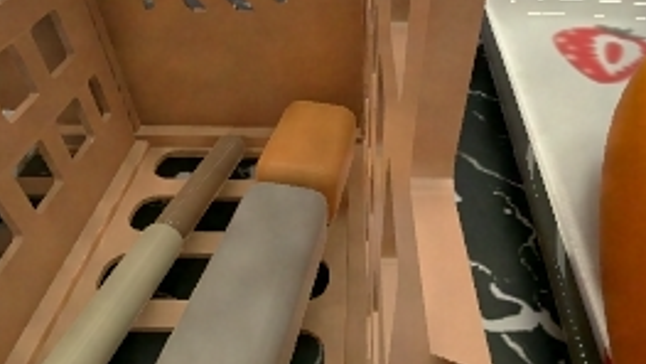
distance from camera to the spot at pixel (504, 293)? 119 mm
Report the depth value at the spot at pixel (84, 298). 118 mm
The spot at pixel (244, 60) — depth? 154 mm
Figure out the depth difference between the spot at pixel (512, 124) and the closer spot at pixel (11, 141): 45 mm
